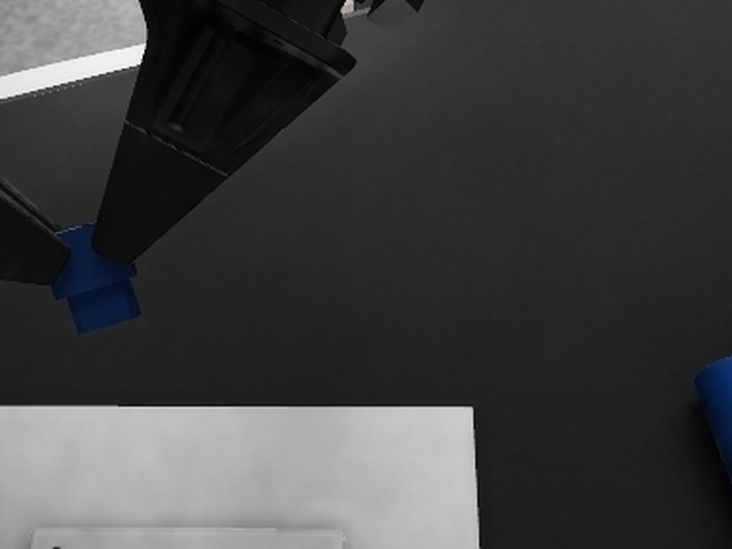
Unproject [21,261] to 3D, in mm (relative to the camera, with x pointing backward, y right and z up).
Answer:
(-245, -84, 3)

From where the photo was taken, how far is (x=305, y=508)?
367mm

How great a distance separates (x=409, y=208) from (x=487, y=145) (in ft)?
0.16

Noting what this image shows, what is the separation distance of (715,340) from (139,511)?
9.12 inches

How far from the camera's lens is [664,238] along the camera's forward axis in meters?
0.42

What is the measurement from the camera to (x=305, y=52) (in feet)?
0.73

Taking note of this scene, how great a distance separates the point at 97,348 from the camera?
1.328ft

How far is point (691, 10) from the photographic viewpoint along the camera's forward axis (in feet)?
1.58

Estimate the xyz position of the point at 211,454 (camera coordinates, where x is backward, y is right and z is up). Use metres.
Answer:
(-0.377, -0.058, -0.067)

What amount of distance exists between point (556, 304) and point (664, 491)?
8.3 cm

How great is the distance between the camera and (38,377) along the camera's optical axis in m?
0.40

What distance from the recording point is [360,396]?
0.39 metres

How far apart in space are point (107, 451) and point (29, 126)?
0.549 feet

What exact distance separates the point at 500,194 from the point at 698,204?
8.4cm

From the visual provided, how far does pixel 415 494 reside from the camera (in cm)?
36.8

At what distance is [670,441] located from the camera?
0.38 metres

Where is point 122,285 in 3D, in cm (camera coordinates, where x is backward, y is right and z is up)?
(-25.7, -6.3, -0.3)
